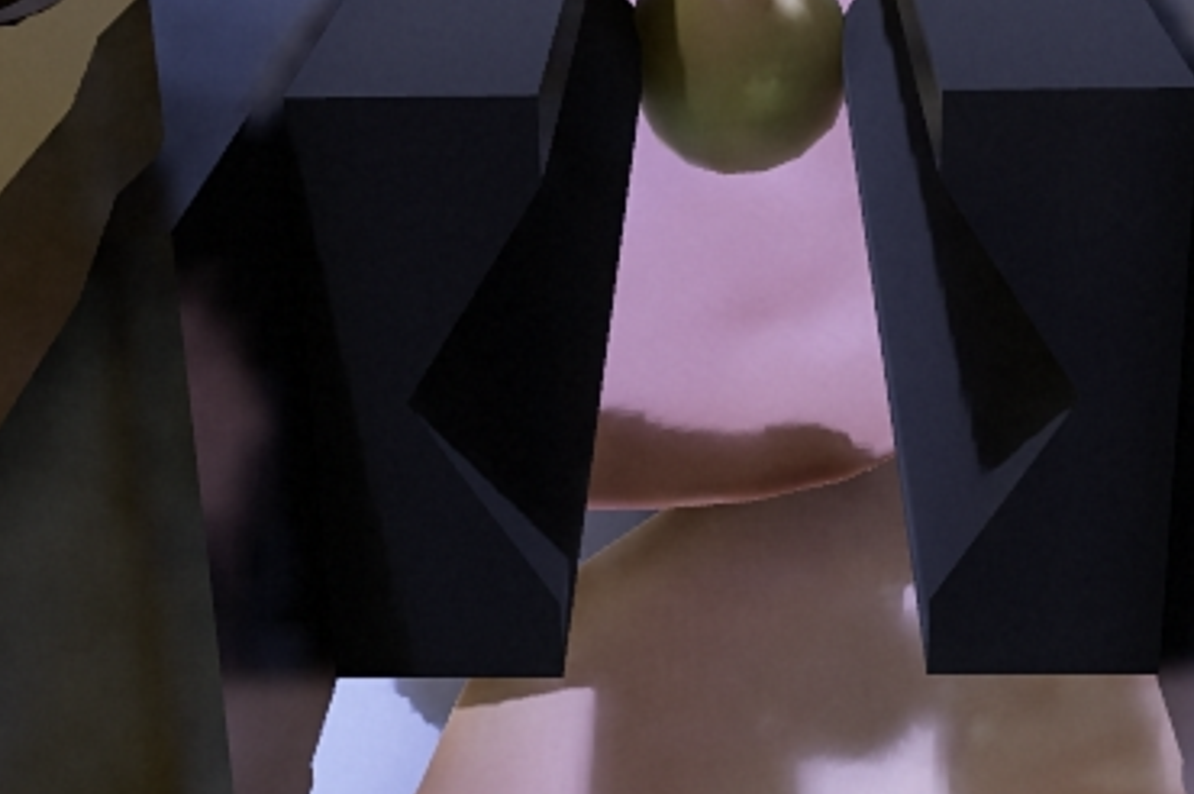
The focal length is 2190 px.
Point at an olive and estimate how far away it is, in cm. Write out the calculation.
Position in the image: (721, 37)
Endpoints: (642, 46), (841, 46)
Apparent span = 841 - 642 = 199 px
Actual span: about 1.2 cm
Distance from the camera = focal length * actual span / apparent span = 2190 * 1.2 / 199 = 13.2 cm
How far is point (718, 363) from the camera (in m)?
0.165
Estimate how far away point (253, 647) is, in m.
0.060
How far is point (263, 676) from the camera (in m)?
0.061
